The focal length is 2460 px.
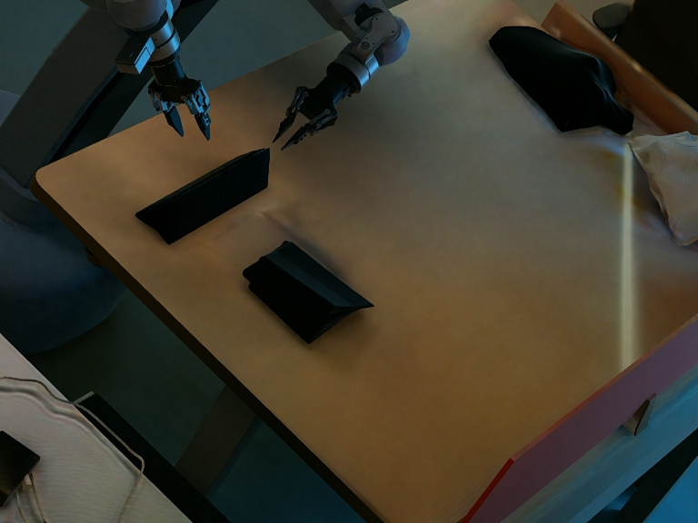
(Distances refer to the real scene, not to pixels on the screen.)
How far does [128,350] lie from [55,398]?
4.369 feet

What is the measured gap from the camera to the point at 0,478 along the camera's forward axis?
3.52 metres

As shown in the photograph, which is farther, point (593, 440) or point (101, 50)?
point (101, 50)

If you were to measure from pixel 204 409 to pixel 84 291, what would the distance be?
0.42m

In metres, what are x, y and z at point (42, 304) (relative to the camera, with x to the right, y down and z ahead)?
(-0.588, 0.083, 4.711)

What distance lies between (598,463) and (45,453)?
1.02 m

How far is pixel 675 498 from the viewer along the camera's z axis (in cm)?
554.5

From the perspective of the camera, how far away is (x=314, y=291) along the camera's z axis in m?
4.09

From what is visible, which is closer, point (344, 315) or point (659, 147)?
point (344, 315)

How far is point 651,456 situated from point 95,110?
3.983 feet

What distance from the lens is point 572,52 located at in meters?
5.14

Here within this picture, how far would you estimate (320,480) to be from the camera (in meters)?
5.04

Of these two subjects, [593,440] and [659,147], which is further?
[659,147]

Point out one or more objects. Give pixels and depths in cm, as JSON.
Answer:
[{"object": "folded black towel", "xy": [256, 268], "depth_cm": 415.5}]

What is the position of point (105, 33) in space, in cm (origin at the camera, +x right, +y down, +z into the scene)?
(-44.4, -41.8, 449.0)

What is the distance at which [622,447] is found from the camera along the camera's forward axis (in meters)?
4.23

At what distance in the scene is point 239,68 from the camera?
234.90 inches

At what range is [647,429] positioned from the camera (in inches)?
169.37
